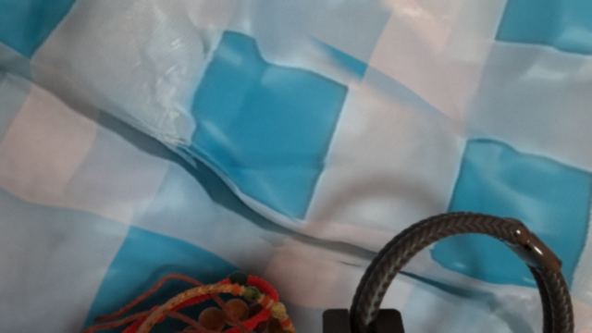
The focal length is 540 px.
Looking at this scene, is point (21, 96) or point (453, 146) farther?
point (453, 146)

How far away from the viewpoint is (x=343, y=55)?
0.217 m

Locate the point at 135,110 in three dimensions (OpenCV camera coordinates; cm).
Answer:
(-5.8, -2.0, 19.7)

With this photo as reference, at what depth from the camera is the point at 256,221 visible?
210mm

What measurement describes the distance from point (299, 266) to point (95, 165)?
9.0 centimetres

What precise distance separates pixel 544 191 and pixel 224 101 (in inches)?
5.43

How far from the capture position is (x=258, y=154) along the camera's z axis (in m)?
0.205

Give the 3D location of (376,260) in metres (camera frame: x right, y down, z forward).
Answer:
(0.024, 0.028, 0.164)

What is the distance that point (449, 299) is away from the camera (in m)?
0.228

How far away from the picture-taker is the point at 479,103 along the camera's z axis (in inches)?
9.22

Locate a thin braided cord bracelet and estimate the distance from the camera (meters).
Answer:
(147,325), 0.194 meters

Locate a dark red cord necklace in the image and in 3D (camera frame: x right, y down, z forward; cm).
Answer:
[165, 279], at (-4.9, 4.2, 20.2)

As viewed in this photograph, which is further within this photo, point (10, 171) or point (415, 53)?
point (415, 53)

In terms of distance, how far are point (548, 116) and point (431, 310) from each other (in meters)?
0.096

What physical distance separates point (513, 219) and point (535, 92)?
8.7 cm

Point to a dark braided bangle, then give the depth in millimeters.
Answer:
[552,323], 179 millimeters

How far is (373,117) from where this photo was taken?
21.9 cm

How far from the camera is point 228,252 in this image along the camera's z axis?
22.2 centimetres

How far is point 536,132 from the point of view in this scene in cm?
23.1
